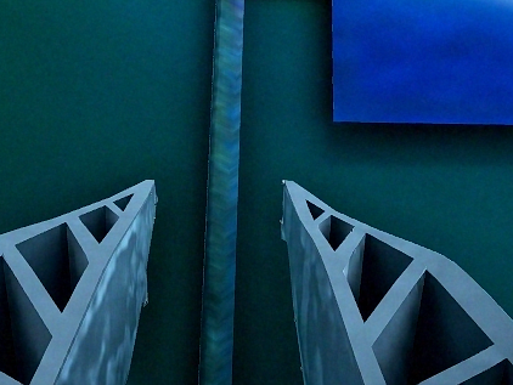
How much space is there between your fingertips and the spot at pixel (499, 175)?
Approximately 5.4 centimeters
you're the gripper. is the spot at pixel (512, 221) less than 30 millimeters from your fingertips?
No
